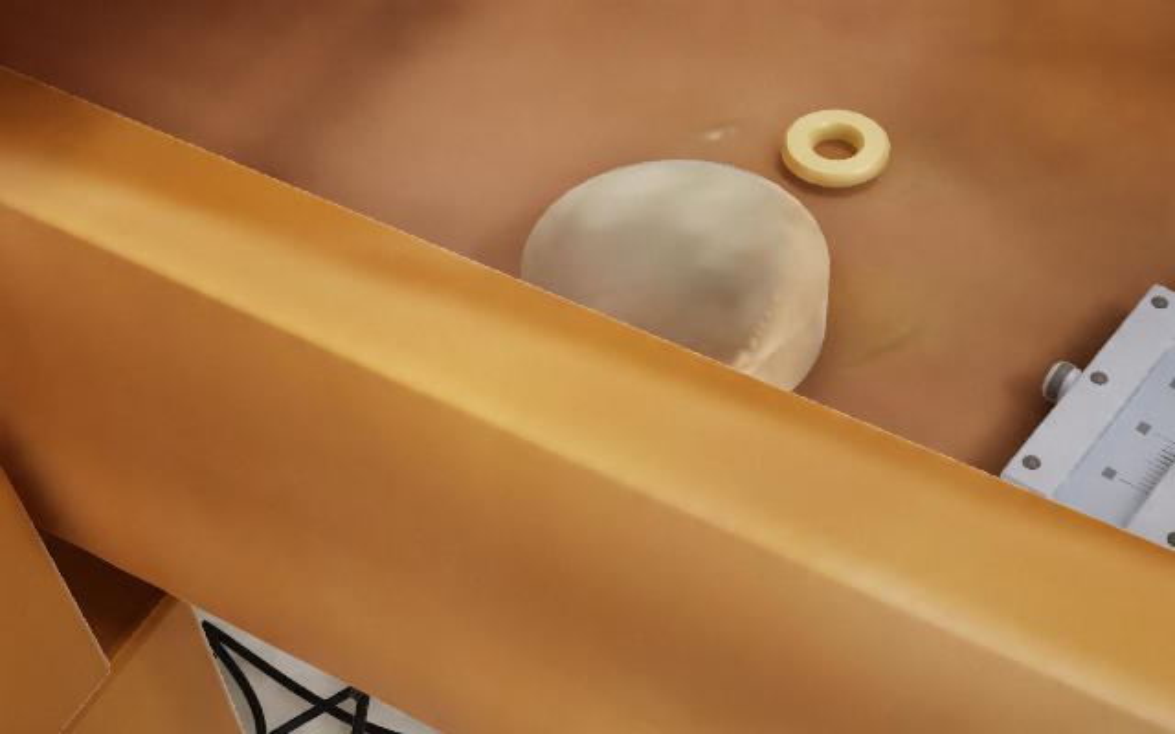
The pale yellow ring at pixel (847,173) measures 0.7 in across.
From the lens, the pale yellow ring at pixel (847,173) is about 10.3 in away.
